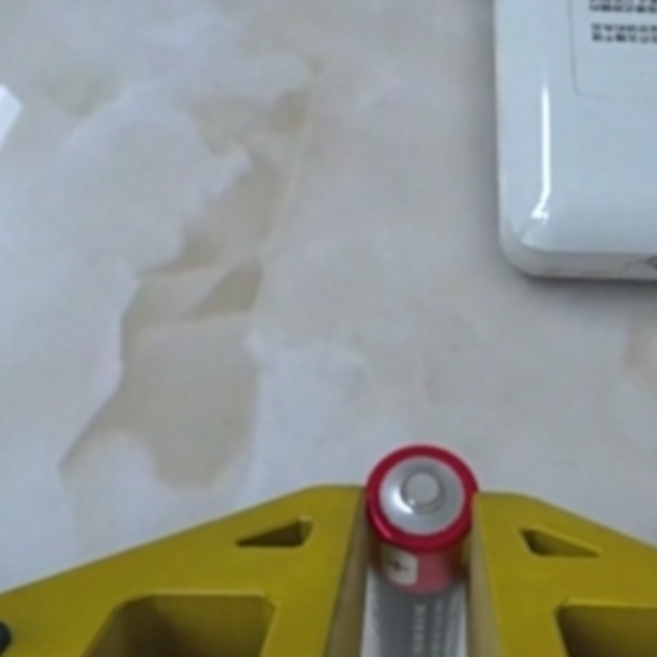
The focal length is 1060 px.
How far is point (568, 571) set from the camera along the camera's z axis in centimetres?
7.5

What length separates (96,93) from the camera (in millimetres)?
196

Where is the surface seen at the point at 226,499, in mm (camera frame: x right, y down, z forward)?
(-16, 27, 171)

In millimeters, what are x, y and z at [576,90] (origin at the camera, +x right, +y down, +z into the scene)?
(42, -40, 172)

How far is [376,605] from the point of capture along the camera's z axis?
10.4 cm

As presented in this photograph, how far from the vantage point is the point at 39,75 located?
19.8 centimetres

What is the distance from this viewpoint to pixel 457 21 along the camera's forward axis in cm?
20.1

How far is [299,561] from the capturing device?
7.7 centimetres

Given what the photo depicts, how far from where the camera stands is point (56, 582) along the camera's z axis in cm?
7.4

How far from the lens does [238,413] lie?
0.176 m

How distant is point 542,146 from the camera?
0.559ft
